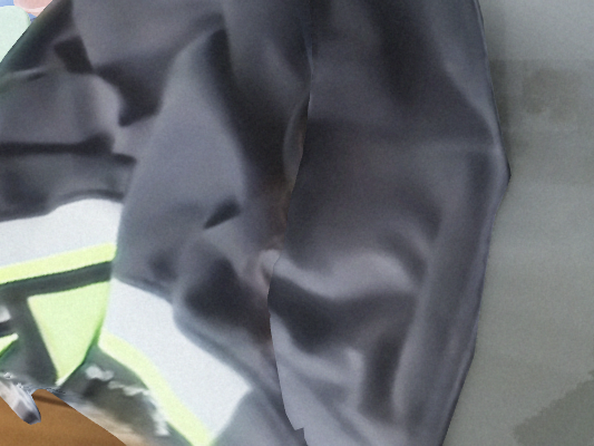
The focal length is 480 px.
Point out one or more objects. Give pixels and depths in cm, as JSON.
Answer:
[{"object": "black garment", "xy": [340, 284], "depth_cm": 25.3}]

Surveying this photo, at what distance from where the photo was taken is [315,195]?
10.98 inches

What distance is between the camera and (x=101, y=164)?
0.341 metres

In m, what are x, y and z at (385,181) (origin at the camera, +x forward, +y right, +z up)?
(0.269, 0.049, 0.023)

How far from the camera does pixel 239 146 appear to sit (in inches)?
10.91

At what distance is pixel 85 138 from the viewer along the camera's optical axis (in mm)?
358

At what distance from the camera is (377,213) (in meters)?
0.263

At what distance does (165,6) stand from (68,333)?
0.751ft

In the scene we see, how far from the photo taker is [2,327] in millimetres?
336

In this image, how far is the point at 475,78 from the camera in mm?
282

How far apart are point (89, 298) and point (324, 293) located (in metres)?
0.162

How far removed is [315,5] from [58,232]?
0.239m

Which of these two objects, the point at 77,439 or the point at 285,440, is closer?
the point at 285,440

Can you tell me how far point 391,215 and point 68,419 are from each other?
0.744 metres

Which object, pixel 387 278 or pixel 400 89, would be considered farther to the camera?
pixel 400 89

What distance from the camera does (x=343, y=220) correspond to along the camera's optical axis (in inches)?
10.51

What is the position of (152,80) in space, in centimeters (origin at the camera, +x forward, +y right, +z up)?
(32.2, -9.7, 9.5)
